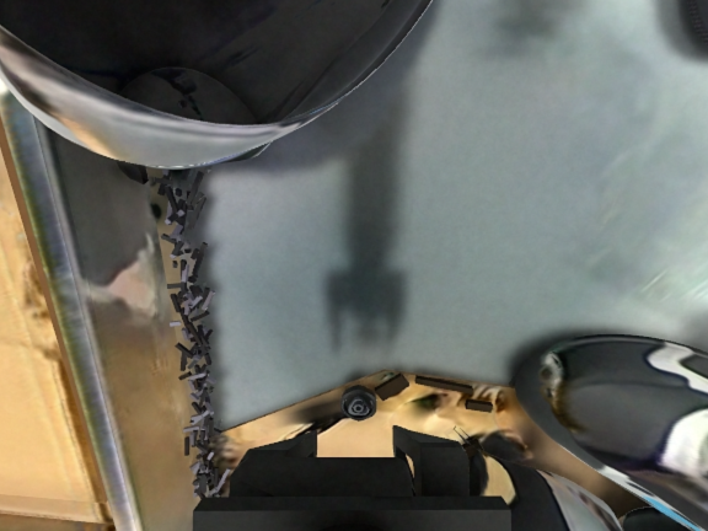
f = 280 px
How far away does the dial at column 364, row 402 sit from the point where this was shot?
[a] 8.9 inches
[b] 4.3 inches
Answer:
[a]
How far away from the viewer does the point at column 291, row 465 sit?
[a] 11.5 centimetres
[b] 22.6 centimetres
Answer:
[a]
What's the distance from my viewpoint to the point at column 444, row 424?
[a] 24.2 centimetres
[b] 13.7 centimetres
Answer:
[a]
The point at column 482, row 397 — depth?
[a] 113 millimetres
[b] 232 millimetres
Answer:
[b]
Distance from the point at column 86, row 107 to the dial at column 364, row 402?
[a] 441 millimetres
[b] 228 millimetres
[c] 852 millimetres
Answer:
[b]
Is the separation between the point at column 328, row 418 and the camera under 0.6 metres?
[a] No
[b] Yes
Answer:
[b]
